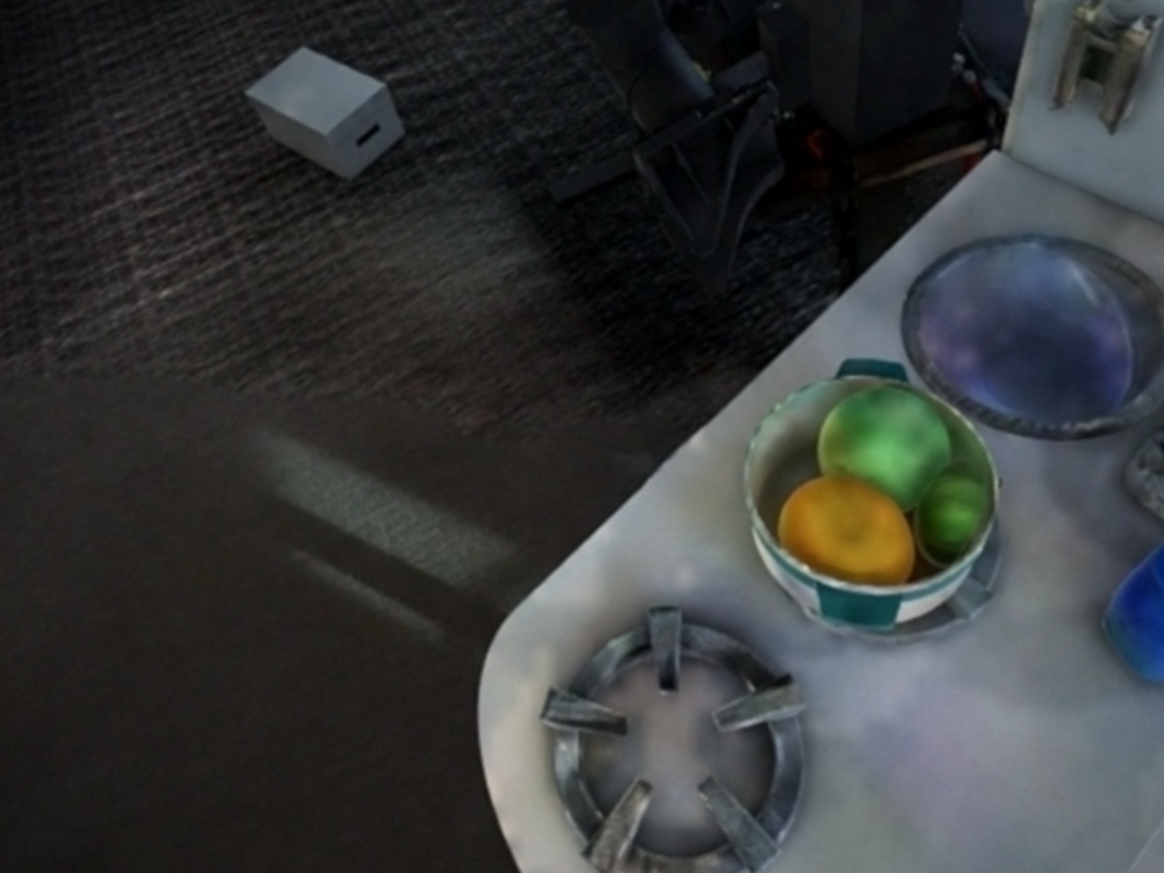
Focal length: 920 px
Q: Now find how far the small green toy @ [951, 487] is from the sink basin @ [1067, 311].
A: I'd say 28.0 cm.
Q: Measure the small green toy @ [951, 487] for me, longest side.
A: I'd guess 5.4 cm.
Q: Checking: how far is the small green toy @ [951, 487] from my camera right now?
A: I'd say 44.6 cm.
